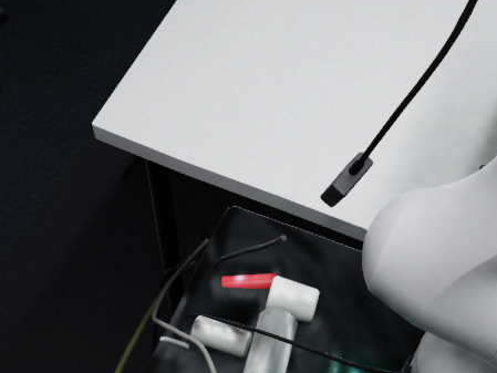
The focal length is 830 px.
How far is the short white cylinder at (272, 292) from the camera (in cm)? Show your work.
Physical span ≈ 12.4 cm
Edges: (223, 276), (316, 306)
Span in the image = √((316 − 223)² + (306 − 276)²) = 98 px
Distance from the camera = focal length × physical span ÷ span in the image = 830 × 12.4 ÷ 98 = 105.0 cm
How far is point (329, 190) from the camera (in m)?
0.786
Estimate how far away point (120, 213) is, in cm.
203.5
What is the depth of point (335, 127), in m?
1.252
